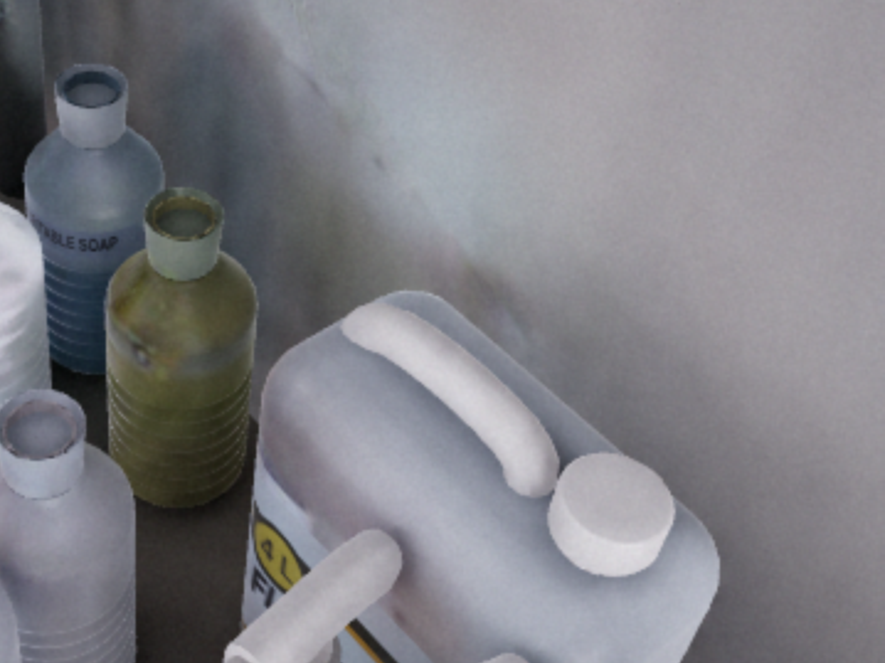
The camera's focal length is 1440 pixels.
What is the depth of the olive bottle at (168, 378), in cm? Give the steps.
Physical span ≈ 8.4 cm
Edges: (106, 376), (251, 381)
Span in the image = √((251 − 106)² + (381 − 376)²) = 145 px
Depth = focal length × physical span ÷ span in the image = 1440 × 8.4 ÷ 145 = 83.4 cm
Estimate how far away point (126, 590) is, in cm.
73.3
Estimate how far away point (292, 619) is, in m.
0.530
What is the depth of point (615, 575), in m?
0.540
